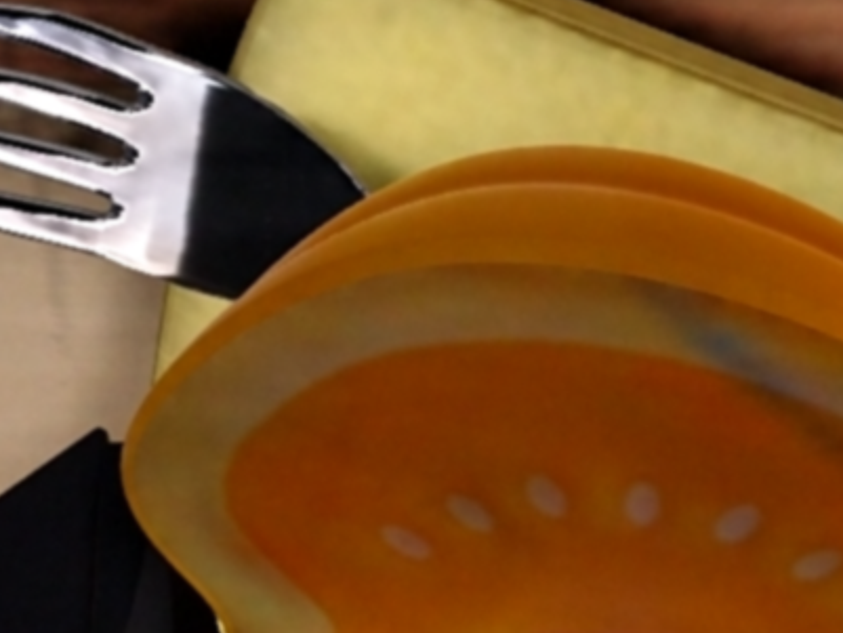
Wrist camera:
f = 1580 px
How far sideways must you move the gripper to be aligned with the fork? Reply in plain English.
To be in line with the fork, the fingertips should slide 1.4 in left.
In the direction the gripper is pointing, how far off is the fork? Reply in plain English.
The fork lies ahead of the gripper tips, along the gripper axis, by 2.9 in.
